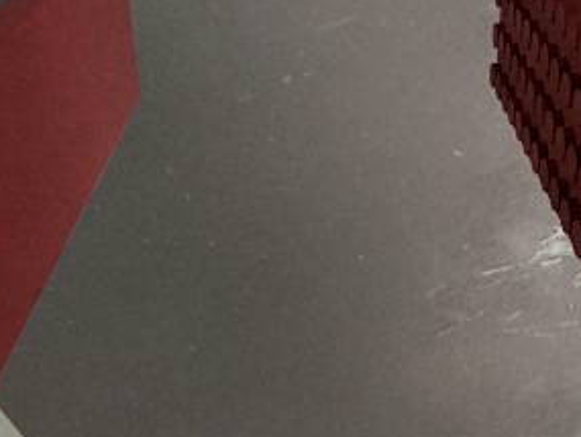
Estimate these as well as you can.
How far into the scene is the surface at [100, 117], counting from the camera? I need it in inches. 3.5 inches
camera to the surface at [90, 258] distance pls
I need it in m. 0.230 metres
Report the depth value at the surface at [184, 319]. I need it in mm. 239 millimetres
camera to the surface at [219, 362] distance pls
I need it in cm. 24.7 centimetres
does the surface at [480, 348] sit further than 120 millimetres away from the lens yes
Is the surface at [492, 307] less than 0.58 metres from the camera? yes
